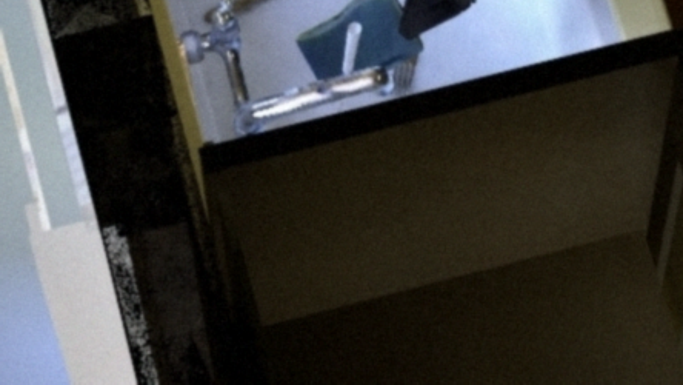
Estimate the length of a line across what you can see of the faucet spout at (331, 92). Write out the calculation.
Physical span ~ 17.0 cm
Opposite edges: (235, 119), (393, 76)
Apparent span = sqrt((393 - 235)**2 + (119 - 76)**2) = 164 px
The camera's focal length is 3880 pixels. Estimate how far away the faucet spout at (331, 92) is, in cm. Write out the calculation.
Distance from the camera = focal length * physical span / apparent span = 3880 * 17.0 / 164 = 402.2 cm
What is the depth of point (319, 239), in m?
2.691
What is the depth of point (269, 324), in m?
2.837
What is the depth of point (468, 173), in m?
2.648
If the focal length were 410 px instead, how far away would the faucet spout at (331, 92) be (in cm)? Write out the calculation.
Distance from the camera = focal length * physical span / apparent span = 410 * 17.0 / 164 = 42.5 cm
